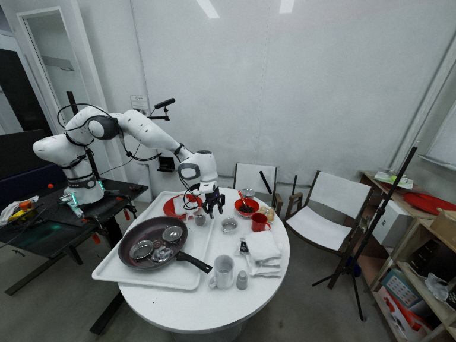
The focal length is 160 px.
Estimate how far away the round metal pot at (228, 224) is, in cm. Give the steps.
Actual size ≈ 10.1 cm
Edges: (220, 225), (238, 225)
Size in the image = 238 − 220 = 18 px
Distance from the camera = focal length × actual size / size in the image = 160 × 10.1 / 18 = 89.8 cm
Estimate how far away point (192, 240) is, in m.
0.845
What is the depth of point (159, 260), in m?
0.724
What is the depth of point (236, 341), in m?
1.020
